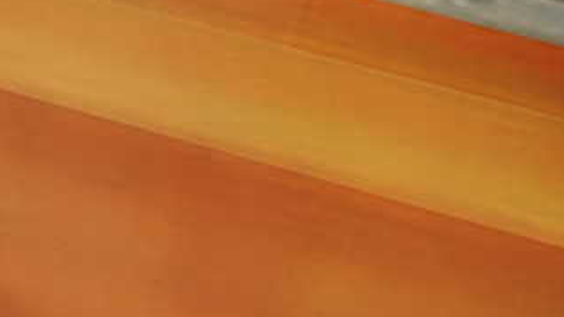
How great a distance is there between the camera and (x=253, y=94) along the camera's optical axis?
8.92 inches

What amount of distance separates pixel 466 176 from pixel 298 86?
1.48 inches

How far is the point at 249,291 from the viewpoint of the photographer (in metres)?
0.201

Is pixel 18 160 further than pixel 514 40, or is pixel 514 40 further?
pixel 514 40

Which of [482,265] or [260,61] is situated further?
[260,61]

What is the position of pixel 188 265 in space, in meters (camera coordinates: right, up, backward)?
(-0.017, -0.019, -0.203)

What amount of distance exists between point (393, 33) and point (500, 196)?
0.043 meters

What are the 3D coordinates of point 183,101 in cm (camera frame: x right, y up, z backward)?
(-2.0, 1.1, -22.4)

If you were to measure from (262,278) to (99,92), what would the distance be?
52mm

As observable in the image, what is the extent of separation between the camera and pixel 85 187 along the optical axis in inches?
8.31

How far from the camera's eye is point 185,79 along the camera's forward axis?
0.227 metres

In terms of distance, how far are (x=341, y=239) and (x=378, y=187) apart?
1.4 cm

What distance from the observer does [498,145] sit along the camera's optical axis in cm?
22.3

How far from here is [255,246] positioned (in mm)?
206

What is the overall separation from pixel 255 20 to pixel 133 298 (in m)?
0.069

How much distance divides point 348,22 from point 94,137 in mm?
60

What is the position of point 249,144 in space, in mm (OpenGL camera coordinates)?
(-6, 3, -219)

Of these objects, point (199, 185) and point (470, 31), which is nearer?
point (199, 185)

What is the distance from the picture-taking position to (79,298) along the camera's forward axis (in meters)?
0.198

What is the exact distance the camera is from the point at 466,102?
0.751ft

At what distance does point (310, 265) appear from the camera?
205 millimetres
